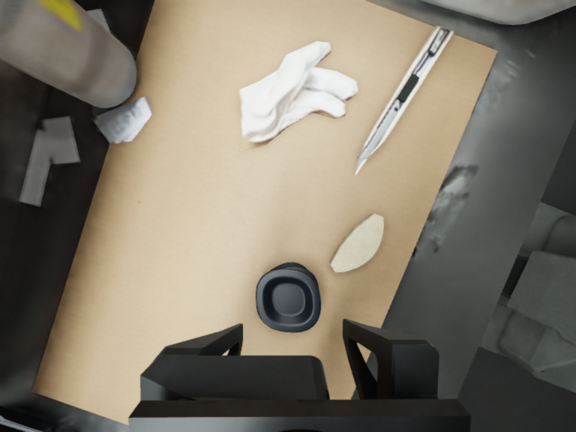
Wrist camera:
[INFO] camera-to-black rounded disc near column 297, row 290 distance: 22.5cm
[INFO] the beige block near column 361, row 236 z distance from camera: 22.5cm
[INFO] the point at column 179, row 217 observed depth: 23.7cm
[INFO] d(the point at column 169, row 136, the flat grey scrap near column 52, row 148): 12.3cm
